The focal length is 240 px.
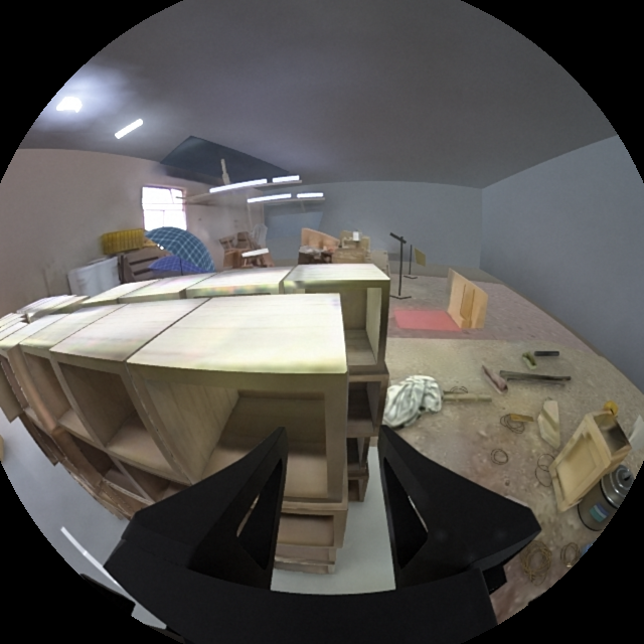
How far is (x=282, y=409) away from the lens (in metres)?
0.17

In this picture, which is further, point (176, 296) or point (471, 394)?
point (471, 394)

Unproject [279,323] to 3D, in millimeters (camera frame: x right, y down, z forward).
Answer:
(-19, 1, 106)

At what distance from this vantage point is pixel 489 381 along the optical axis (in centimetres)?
58.1

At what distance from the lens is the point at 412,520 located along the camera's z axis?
6.4cm

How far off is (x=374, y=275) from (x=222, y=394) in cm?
15.3

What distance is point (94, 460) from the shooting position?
0.463 feet

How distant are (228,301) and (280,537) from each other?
18.3 centimetres

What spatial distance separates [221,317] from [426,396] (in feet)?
1.80

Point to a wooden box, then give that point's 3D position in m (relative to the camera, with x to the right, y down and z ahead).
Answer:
(554, 465), at (0.463, 0.285, 0.255)

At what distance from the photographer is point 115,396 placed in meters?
0.13

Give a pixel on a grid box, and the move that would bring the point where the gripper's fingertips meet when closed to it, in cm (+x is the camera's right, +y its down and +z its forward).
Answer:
[91, 468], offset (-25.4, 10.6, 3.8)

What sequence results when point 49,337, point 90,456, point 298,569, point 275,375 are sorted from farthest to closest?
point 298,569
point 90,456
point 49,337
point 275,375

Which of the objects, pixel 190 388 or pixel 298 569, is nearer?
pixel 190 388

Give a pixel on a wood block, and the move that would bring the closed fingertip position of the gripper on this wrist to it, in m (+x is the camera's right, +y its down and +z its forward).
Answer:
[546,422], offset (0.545, 0.193, 0.270)

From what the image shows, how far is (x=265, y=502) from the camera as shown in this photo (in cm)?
7.4

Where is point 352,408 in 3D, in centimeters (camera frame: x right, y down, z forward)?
(3.8, 10.6, 28.3)

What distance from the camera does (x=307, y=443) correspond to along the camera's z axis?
135mm

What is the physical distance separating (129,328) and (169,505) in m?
0.11

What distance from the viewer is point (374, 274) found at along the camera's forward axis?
205 mm
